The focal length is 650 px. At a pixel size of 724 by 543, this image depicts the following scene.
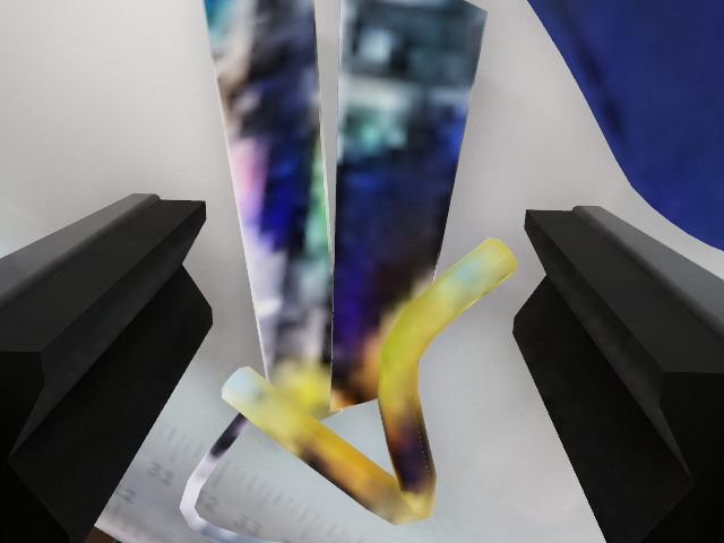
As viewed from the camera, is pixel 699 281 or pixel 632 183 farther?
pixel 632 183

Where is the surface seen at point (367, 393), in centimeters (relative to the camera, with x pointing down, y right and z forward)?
(2.0, 0.1, 10.5)

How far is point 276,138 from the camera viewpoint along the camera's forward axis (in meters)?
0.107

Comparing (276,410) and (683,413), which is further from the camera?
(276,410)

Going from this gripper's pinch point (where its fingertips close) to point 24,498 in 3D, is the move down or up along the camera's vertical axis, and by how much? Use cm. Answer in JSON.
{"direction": "down", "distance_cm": 2.2}

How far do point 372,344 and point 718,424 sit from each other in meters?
0.058

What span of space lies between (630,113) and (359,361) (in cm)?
6.3

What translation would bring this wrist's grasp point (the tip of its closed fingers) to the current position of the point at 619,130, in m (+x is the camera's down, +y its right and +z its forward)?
(-0.023, 0.044, 0.002)

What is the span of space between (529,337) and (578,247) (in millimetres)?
20

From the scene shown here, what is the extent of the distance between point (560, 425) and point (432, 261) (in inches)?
1.32

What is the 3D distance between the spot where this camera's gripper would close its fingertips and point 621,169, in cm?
4.7

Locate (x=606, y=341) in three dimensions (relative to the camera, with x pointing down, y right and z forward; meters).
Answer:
(0.007, 0.026, 0.068)

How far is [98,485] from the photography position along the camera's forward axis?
66 mm

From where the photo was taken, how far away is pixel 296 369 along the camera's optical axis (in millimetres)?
108

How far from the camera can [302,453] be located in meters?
0.103

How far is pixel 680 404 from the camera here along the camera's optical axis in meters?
0.053

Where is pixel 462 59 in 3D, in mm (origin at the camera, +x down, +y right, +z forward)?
(-33, 16, 102)

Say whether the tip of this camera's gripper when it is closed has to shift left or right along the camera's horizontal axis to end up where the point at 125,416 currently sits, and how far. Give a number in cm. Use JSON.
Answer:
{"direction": "left", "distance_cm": 2.8}

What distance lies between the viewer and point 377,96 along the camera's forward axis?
0.103 meters

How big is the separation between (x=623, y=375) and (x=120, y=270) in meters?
0.055

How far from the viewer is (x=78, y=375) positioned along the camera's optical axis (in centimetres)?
6.8

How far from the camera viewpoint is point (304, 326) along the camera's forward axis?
0.352 ft

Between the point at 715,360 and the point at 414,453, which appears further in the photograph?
the point at 414,453

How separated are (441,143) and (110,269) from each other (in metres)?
0.055

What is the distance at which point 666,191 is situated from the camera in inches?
4.41
